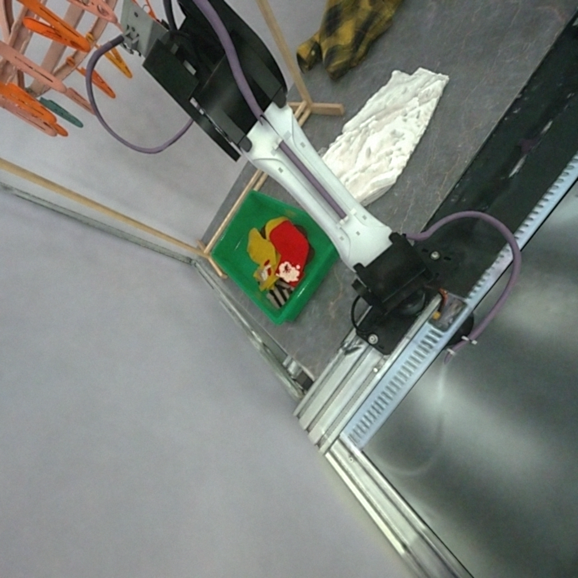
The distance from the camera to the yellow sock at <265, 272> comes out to 54.6 centimeters.
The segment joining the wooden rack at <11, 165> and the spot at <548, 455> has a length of 93.8 centimeters.
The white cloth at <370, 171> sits 43.3 centimeters from the camera.
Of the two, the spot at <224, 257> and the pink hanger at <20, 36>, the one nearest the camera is the pink hanger at <20, 36>.
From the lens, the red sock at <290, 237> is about 51.6 centimeters away.
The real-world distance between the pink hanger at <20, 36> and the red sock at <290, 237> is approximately 50.8 centimeters.
